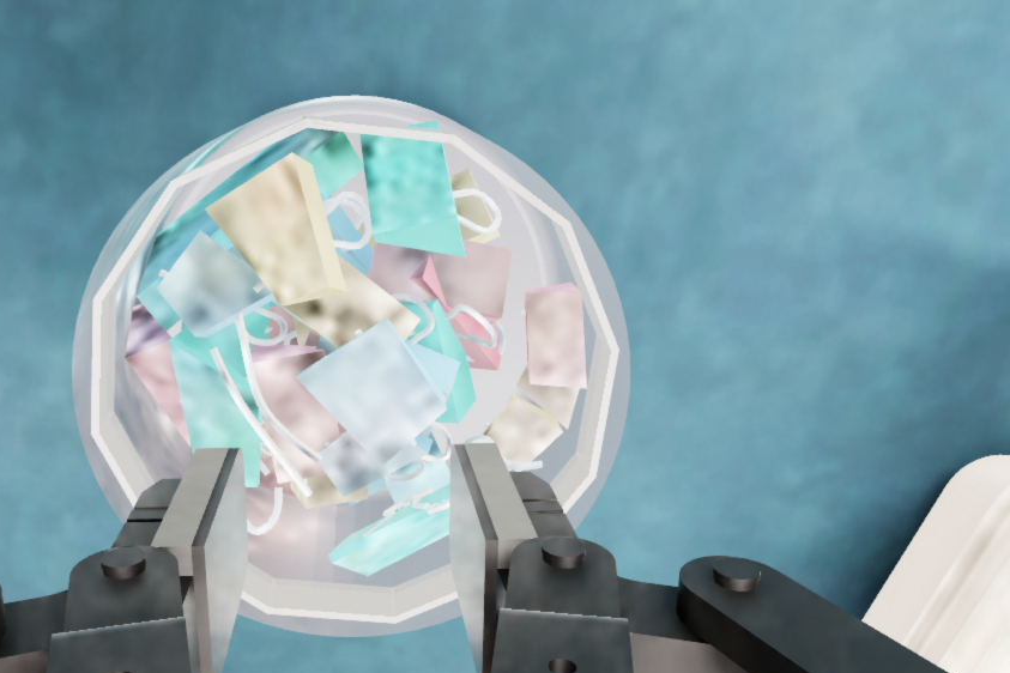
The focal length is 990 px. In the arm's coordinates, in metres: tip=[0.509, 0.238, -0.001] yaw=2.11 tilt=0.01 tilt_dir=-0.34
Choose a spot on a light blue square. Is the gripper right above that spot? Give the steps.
Light blue square: pixel (409, 401)
Spot straight below the gripper: (351, 406)
Gap right in the picture ≈ 0.011 m
Gap up in the picture ≈ 0.007 m
Picture right, in the arm's axes = (cos(yaw), sin(yaw)) = (cos(2.11), sin(2.11)) = (-0.513, 0.858)
Picture up, in the arm's axes = (-sin(yaw), cos(yaw)) = (-0.858, -0.513)
Move = gap right * picture right + gap up * picture up = 0.011 * (-0.513, 0.858) + 0.007 * (-0.858, -0.513) = (-0.012, 0.006) m
Goal = tip + move = (0.509, 0.238) + (-0.012, 0.006) = (0.497, 0.244) m
Length of the move = sqrt((-0.012)^2 + 0.006^2) = 0.013 m
Lined up (within 0.02 m)? 0.013 < 0.02, so yes
